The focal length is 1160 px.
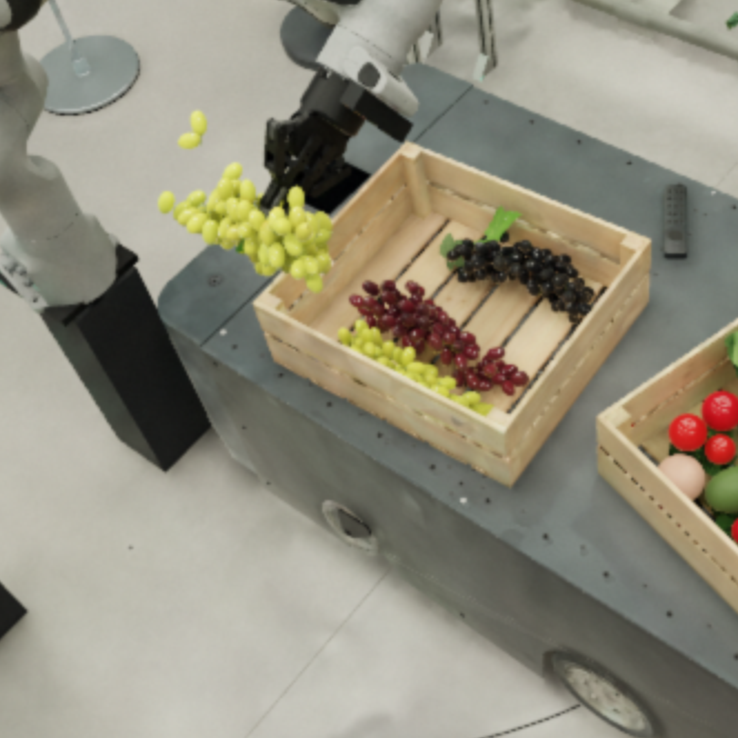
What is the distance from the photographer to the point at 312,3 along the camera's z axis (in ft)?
4.345

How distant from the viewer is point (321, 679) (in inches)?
78.03

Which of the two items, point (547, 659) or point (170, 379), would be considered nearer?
point (547, 659)

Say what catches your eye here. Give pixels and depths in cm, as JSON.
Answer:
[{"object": "stand", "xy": [96, 61], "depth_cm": 308.4}]

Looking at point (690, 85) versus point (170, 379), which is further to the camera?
point (690, 85)

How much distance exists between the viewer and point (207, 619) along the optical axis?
6.851ft

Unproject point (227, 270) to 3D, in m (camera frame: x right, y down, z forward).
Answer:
(-0.231, -0.162, 1.935)

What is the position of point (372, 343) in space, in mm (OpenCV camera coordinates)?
(5, -36, 1665)

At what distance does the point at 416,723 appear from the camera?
75.04 inches

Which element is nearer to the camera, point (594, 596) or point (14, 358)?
point (594, 596)

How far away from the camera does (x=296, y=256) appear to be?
4.397 feet

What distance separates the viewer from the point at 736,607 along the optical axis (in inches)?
56.04

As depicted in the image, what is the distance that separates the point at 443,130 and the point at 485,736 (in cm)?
103.5

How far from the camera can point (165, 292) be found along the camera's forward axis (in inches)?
75.93

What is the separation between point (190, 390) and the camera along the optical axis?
223.4 cm

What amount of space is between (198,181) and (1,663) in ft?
3.969

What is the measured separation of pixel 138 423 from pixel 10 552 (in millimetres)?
373

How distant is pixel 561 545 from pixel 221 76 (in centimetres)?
186.4
